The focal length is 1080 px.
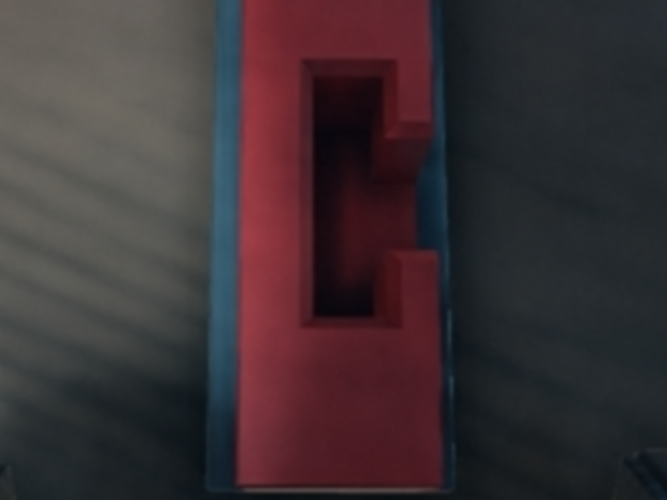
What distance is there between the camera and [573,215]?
0.408 feet

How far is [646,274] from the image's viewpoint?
0.123 m

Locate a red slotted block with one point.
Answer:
[317, 378]

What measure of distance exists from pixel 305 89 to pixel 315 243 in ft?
0.061

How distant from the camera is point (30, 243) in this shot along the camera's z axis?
0.397 feet

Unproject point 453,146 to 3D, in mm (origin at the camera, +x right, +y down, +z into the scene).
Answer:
(14, -12, 126)

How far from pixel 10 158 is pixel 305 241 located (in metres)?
0.045

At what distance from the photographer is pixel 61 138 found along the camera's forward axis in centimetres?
12.4

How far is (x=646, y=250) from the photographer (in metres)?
0.124

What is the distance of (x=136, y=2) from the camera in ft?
0.420

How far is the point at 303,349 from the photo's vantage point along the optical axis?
9.3 cm

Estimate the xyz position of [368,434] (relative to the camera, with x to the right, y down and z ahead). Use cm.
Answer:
(0.3, 1.6, 9.2)

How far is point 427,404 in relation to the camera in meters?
0.092

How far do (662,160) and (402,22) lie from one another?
4.2cm

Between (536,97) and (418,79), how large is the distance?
3.2cm
